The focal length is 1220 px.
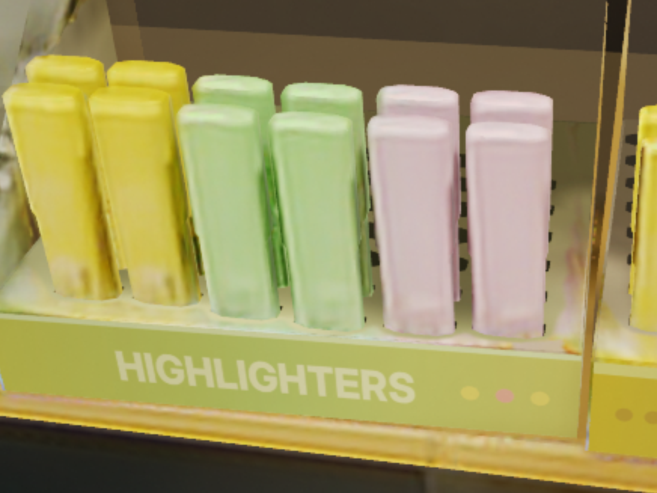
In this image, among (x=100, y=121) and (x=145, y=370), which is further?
(x=145, y=370)

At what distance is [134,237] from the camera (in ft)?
1.161

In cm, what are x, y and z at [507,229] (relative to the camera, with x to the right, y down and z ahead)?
(4.7, -0.4, 32.1)

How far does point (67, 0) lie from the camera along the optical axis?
420 millimetres

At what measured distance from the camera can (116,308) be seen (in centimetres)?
36.6

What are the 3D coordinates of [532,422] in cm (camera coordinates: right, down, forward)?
(5.9, 5.1, 34.9)

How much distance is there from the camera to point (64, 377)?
1.240 ft

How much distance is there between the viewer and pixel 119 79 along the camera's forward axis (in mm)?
342

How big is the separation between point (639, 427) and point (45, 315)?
17.5cm

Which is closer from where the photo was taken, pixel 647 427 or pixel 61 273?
pixel 647 427

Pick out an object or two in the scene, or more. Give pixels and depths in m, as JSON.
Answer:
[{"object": "marker", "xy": [400, 196], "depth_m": 0.320}]

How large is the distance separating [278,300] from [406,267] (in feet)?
0.146

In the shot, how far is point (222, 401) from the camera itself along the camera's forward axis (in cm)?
37.0

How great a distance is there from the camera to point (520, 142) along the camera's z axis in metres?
0.305

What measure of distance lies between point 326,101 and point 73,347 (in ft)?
0.365

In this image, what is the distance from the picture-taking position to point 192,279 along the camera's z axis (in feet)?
1.183

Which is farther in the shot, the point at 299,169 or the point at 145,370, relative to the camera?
the point at 145,370
